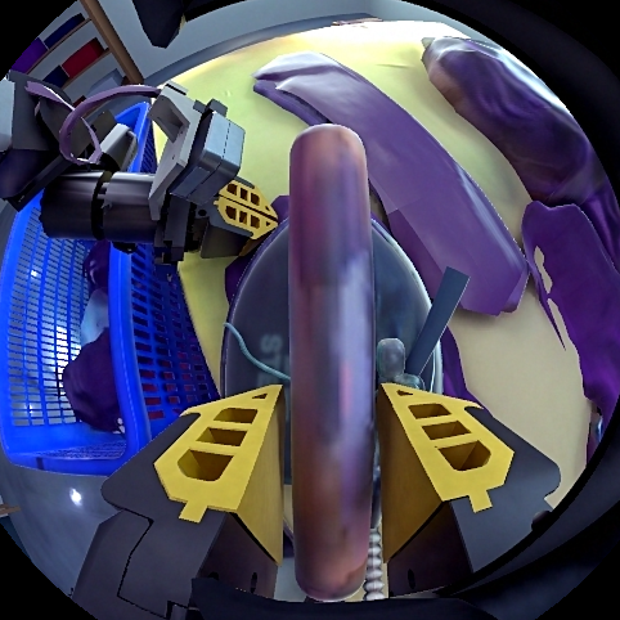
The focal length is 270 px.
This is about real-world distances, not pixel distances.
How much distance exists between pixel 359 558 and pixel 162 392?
0.969 ft

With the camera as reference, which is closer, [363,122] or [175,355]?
[363,122]

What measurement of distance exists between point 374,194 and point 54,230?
0.281 meters

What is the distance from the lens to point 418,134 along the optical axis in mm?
233

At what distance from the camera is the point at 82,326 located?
1.706 ft

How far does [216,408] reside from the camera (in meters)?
0.070

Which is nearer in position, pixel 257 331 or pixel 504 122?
pixel 257 331

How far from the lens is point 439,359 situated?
0.171m

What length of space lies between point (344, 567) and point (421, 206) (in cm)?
25.4

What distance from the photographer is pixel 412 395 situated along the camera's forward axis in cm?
7.6

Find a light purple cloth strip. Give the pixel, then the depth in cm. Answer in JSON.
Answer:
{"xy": [310, 115], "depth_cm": 25.5}

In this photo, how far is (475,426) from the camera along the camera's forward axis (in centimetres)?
5.1

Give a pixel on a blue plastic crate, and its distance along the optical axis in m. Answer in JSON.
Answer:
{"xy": [49, 437], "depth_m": 0.313}

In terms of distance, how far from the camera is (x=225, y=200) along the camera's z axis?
0.588 feet

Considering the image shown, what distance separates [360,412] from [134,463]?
5.9 centimetres

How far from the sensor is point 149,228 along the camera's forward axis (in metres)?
0.161

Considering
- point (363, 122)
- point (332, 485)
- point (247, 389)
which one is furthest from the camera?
point (363, 122)

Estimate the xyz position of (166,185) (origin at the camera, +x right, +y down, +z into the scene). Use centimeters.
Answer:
(-7.7, -6.5, 11.6)

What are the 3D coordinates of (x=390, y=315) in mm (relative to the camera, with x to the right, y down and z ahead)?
(46, 3, 147)
